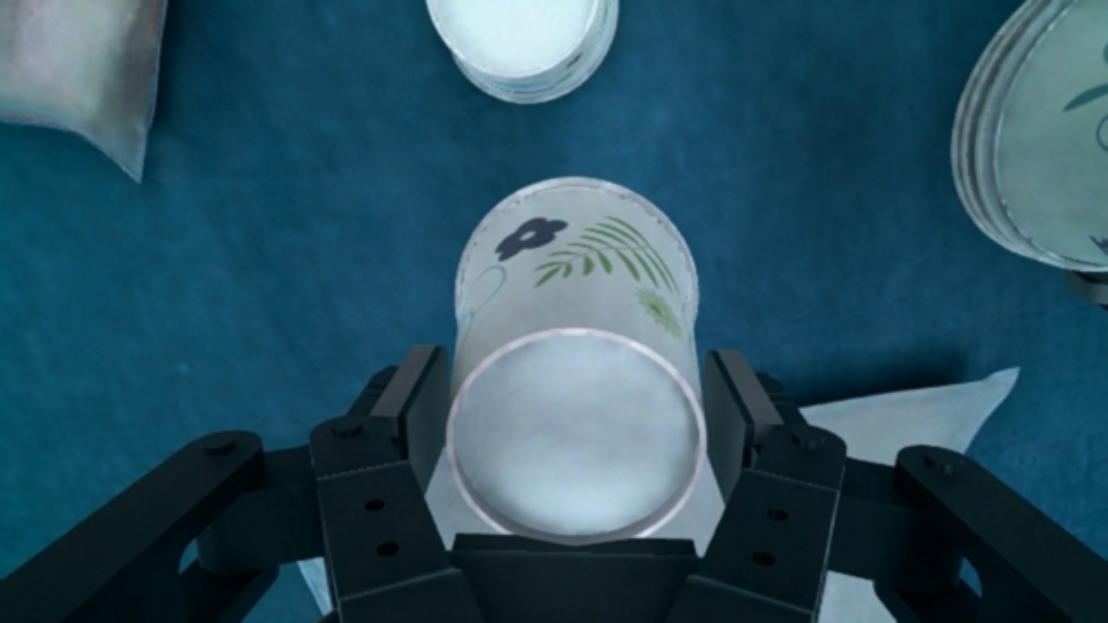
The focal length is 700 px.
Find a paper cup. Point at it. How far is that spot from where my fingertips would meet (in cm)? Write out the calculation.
Where the fingertips would meet: at (575, 391), depth: about 15.6 cm
Paper cup: at (566, 436), depth: about 13.7 cm
Ahead = object depth - fingertip depth = 13.7 - 15.6 = -1.9 cm
Right of the fingertips: about -0.2 cm
Down from the fingertips: about 0.7 cm
Straight-line distance = sqrt(ahead^2 + right^2 + down^2) = sqrt((-1.9)^2 + (-0.2)^2 + 0.7^2) = 2.0 cm
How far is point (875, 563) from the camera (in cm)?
10.7
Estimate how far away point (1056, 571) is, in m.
0.082
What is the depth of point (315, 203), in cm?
31.2
